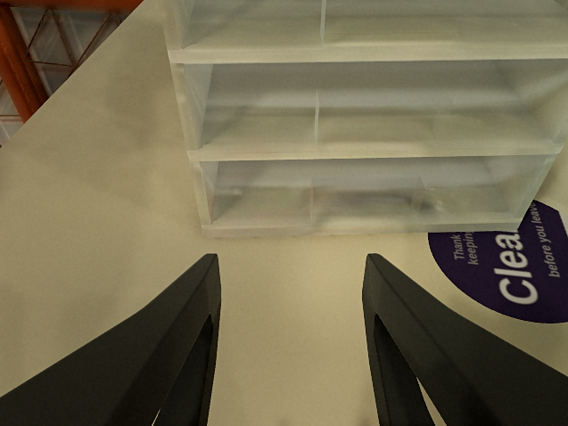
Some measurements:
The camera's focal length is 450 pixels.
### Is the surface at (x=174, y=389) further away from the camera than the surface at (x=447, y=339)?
Yes.

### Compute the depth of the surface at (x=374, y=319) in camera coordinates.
Approx. 3.9 inches.

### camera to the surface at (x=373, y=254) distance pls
Approx. 4.1 inches.

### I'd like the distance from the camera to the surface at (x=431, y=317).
Approx. 2.8 inches.

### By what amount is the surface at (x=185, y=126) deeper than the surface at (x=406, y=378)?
Approx. 6.4 inches.

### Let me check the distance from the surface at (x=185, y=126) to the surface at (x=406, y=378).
Approx. 7.9 inches.

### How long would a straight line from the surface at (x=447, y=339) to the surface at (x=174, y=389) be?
Approx. 2.2 inches.

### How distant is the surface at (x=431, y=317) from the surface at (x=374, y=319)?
Approx. 1.1 inches.

